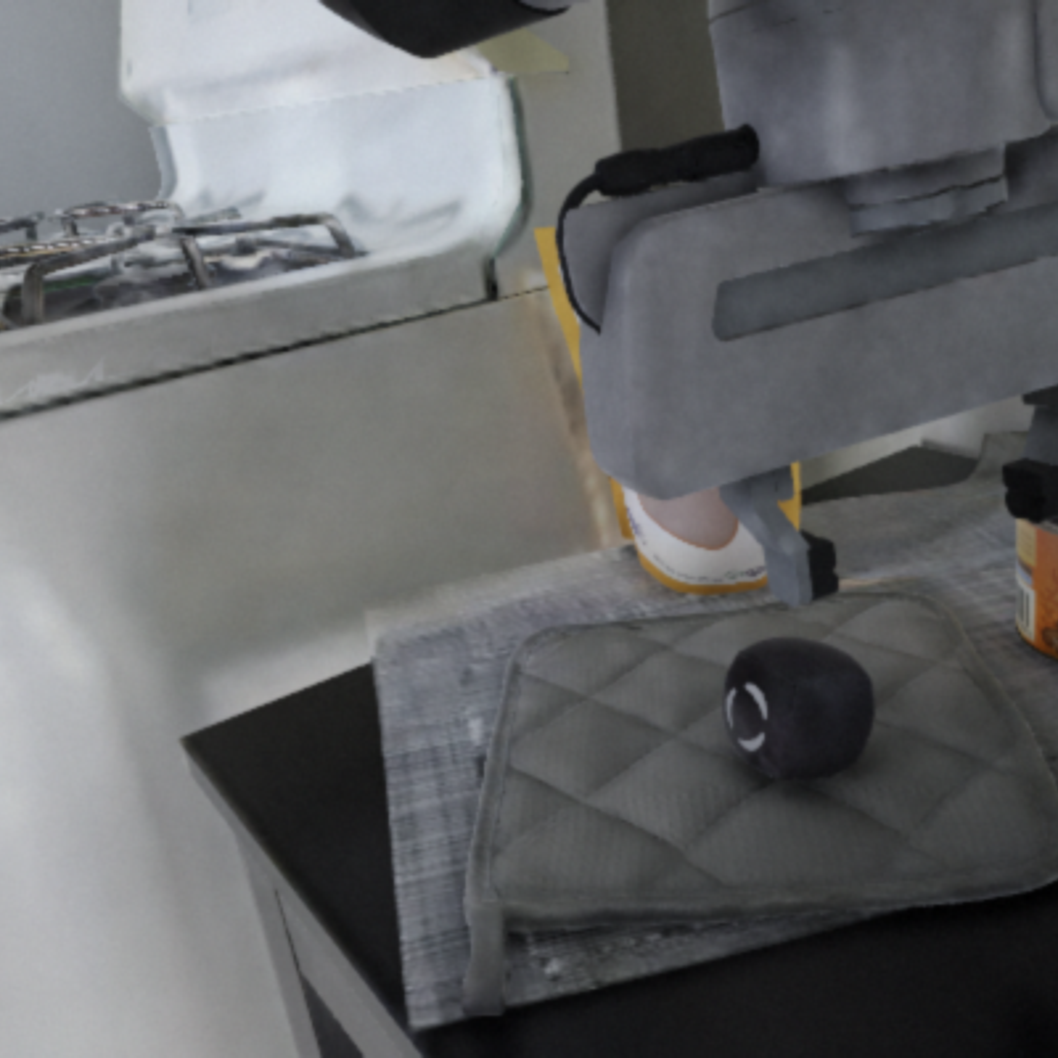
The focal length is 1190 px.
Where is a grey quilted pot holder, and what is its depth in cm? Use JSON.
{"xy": [559, 826], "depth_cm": 42.4}
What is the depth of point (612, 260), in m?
0.313
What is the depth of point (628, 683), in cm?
51.1
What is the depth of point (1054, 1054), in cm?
31.9
